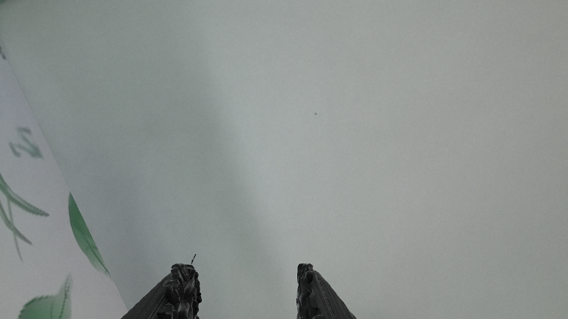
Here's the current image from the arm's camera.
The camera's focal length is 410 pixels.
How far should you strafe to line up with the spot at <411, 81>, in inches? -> 4.9 in to the right or so.
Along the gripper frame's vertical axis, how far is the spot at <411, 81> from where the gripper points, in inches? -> The TCP, moving up or down in the tool frame to center on the spot at <411, 81>, needs to go 1.2 in down.
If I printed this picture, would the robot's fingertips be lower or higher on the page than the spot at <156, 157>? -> The robot's fingertips are lower in the picture.
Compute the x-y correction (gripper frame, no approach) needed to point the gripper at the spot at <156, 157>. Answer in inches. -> Go 3.8 in to the left and 3.9 in down.
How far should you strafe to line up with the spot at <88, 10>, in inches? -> 6.1 in to the left or so.
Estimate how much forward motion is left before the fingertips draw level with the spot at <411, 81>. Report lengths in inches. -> Around 10.4 in to go.
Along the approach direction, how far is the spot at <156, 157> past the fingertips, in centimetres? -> 26.3 cm ahead.
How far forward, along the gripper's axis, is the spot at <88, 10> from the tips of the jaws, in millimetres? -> Close to 313 mm.
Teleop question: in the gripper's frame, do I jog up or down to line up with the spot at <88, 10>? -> Move the gripper up.
